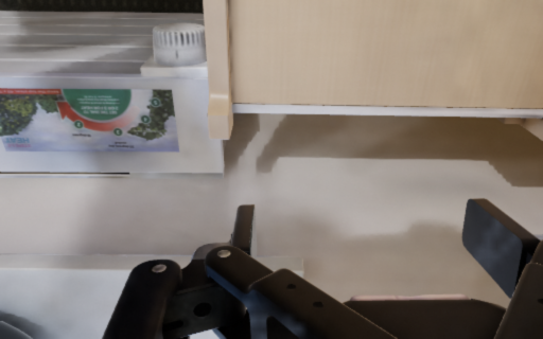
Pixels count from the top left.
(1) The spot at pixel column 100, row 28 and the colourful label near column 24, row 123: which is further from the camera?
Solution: I think the spot at pixel column 100, row 28.
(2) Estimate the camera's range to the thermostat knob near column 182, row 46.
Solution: About 40.3 cm.
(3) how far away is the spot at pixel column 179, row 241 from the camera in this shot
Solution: Close to 37.7 cm.
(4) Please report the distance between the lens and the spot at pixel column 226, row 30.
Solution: Roughly 30.0 cm from the viewpoint.
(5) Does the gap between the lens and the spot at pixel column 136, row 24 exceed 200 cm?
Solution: No.
